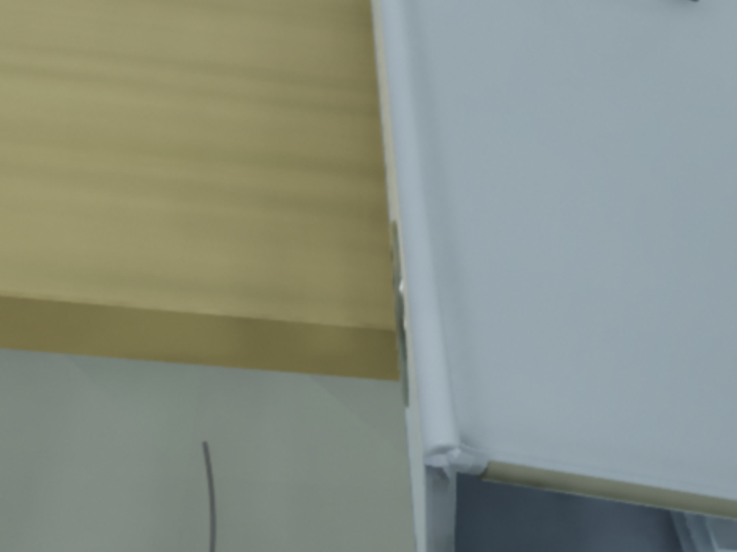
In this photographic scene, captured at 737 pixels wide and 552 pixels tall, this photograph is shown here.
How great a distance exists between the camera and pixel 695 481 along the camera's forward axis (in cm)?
9.3

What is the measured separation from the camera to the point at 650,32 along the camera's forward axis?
17.4cm

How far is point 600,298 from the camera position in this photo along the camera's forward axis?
0.360ft

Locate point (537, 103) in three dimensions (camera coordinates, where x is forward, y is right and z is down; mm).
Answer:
(139, 26, -27)

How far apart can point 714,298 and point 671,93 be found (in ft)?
0.176

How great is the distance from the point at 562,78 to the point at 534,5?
24mm

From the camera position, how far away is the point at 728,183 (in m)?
0.142

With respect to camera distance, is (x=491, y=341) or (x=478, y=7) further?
(x=478, y=7)

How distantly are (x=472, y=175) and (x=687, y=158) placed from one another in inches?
1.73

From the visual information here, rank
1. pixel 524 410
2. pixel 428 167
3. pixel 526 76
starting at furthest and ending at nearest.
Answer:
pixel 526 76
pixel 428 167
pixel 524 410

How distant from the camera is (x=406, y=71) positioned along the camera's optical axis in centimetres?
13.2

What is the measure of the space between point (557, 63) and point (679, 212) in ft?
0.118

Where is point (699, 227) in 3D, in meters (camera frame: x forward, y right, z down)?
(0.129, 0.048, -0.007)

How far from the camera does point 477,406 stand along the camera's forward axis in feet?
0.298

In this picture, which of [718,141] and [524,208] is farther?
[718,141]

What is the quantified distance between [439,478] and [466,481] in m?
0.080

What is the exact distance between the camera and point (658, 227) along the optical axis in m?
0.126

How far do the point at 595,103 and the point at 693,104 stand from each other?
0.078ft

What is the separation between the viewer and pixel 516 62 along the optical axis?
0.481 feet

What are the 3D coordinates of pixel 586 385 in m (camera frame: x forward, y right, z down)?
(0.098, 0.024, 0.012)

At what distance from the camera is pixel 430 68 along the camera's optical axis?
136 millimetres

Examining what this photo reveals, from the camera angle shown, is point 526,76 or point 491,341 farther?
point 526,76

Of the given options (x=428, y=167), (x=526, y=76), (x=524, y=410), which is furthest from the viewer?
(x=526, y=76)
